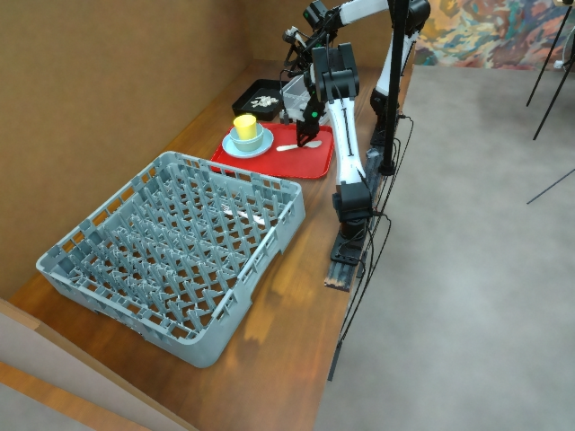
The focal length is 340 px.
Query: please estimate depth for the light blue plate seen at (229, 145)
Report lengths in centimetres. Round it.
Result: 126cm
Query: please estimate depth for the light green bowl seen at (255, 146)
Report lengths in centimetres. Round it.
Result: 120cm
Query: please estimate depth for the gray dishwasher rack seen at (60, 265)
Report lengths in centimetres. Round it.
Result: 89cm
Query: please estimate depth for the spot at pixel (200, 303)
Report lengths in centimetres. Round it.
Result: 82cm
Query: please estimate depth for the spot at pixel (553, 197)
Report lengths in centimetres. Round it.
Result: 196cm
